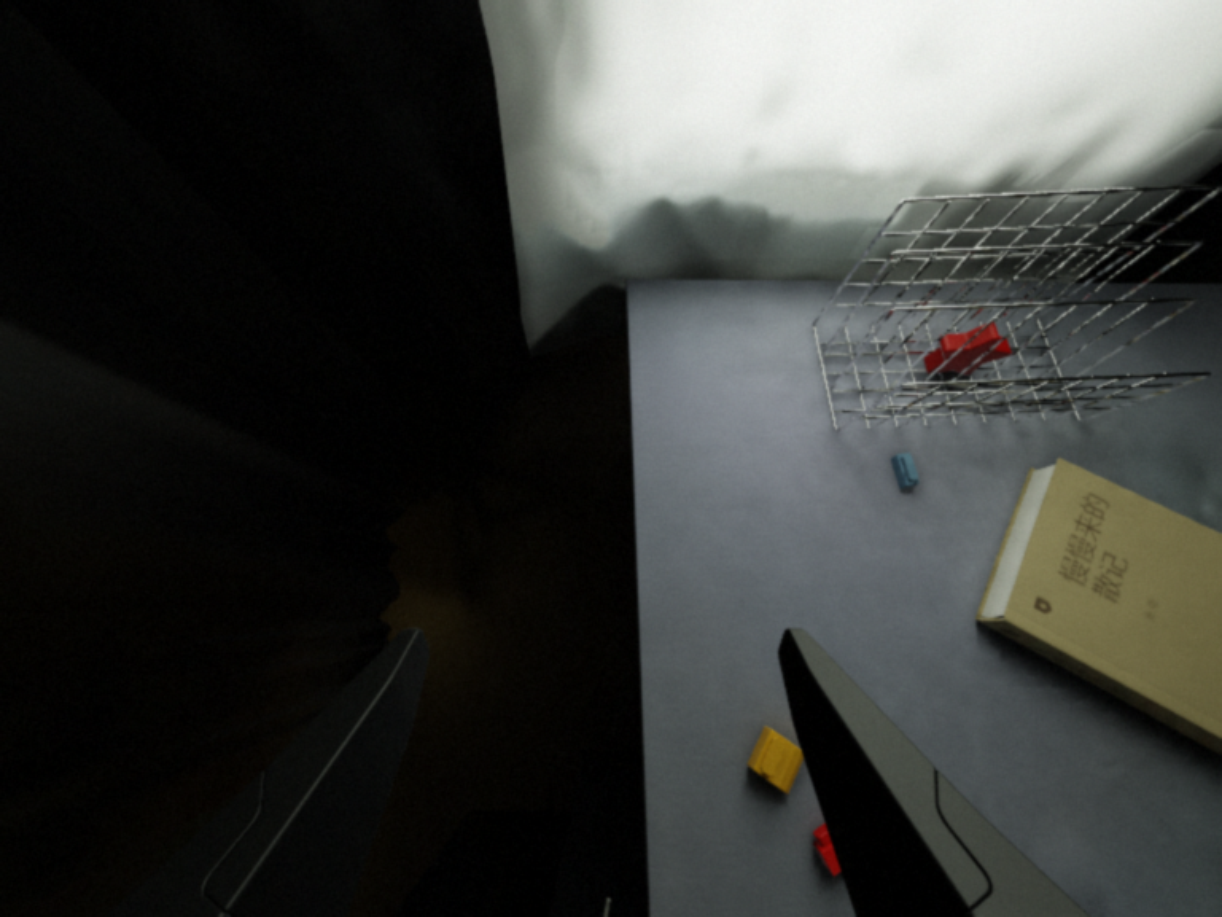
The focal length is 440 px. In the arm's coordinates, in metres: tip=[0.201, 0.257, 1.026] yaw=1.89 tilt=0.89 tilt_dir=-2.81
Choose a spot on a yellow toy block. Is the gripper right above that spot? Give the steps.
Yellow toy block: at (767, 760)
Spot straight below the gripper: (613, 612)
Offset right in the image ≈ 0.116 m
Offset up in the image ≈ -0.097 m
Image right, in the arm's axes = (cos(yaw), sin(yaw)) = (cos(1.89), sin(1.89)) = (-0.314, 0.949)
Image up, in the arm's axes = (-sin(yaw), cos(yaw)) = (-0.949, -0.314)
Move = offset right × image right + offset up × image up = 0.116 × (-0.314, 0.949) + (-0.097) × (-0.949, -0.314) = (0.056, 0.141) m
New position = tip + move = (0.201, 0.257) + (0.056, 0.141) = (0.257, 0.398) m
Distance to move = √(0.056² + 0.141²) = 0.152 m
Lined up (within 0.02 m)? 0.152 ≥ 0.02, so no
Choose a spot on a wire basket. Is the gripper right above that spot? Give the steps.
Wire basket: at (947, 198)
Spot straight below the gripper: (613, 612)
Offset right in the image ≈ 0.244 m
Offset up in the image ≈ 0.290 m
Image right, in the arm's axes = (cos(yaw), sin(yaw)) = (cos(1.89), sin(1.89)) = (-0.314, 0.949)
Image up, in the arm's axes = (-sin(yaw), cos(yaw)) = (-0.949, -0.314)
Move = offset right × image right + offset up × image up = 0.244 × (-0.314, 0.949) + 0.290 × (-0.949, -0.314) = (-0.352, 0.140) m
New position = tip + move = (0.201, 0.257) + (-0.352, 0.140) = (-0.151, 0.397) m
Distance to move = √((-0.352)² + 0.140²) = 0.379 m
Lined up (within 0.02 m)? 0.379 ≥ 0.02, so no
